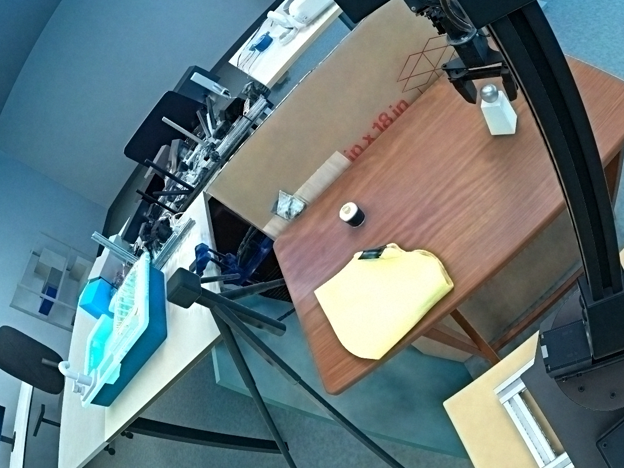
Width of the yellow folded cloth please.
16.6cm
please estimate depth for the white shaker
39.3cm
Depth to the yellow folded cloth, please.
43.2cm
